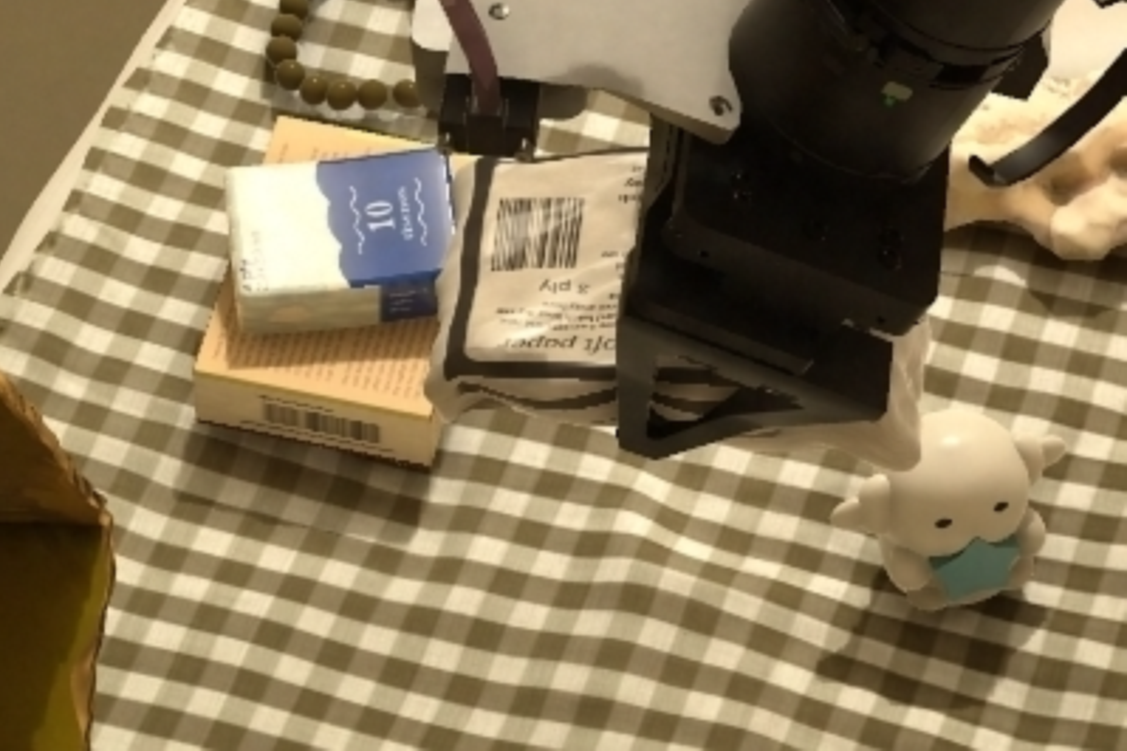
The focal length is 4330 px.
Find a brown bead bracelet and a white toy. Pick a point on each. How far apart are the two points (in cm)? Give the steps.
Brown bead bracelet: pixel (292, 18), depth ≈ 145.3 cm
White toy: pixel (953, 495), depth ≈ 127.1 cm
Offset across the image ≈ 24.3 cm
Depth offset = 145.3 - 127.1 = 18.2 cm
Total distance = sqrt(offset across the image^2 + depth offset^2) = sqrt(24.3^2 + 18.2^2) = 30.4 cm
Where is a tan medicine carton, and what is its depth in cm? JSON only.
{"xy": [343, 413], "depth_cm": 133.7}
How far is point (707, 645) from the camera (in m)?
1.29
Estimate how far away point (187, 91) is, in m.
1.45
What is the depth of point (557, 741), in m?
1.28
